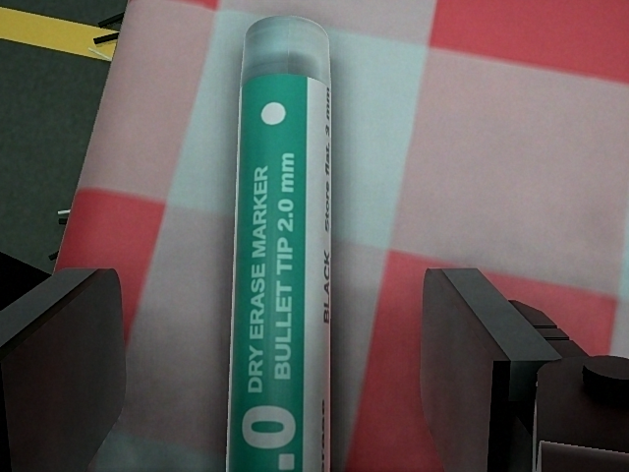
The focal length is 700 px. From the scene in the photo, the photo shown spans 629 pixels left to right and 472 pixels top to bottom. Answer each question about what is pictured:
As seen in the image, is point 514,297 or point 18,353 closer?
point 18,353

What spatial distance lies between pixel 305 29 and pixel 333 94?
0.016m

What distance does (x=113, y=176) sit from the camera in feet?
0.425

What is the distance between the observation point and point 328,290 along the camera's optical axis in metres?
0.114

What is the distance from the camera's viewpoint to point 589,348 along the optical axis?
0.121m

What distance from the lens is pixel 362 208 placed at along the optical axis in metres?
0.127

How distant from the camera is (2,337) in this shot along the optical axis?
6.9cm

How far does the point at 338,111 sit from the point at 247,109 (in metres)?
0.021

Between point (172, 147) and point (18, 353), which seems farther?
point (172, 147)

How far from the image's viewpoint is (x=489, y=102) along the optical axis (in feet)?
0.431

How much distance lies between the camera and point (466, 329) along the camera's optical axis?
7.4 centimetres

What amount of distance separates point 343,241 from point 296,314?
0.022 metres

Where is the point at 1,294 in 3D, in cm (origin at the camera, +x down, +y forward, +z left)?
(3.5, 41.4, 18.6)

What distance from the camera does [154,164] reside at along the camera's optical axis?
130mm

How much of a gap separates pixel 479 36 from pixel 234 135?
51 millimetres

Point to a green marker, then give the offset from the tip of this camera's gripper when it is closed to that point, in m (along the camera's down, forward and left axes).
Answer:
[300, 84], offset (-0.041, 0.019, -0.004)

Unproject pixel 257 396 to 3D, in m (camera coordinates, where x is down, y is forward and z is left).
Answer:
(0.024, 0.105, 0.009)
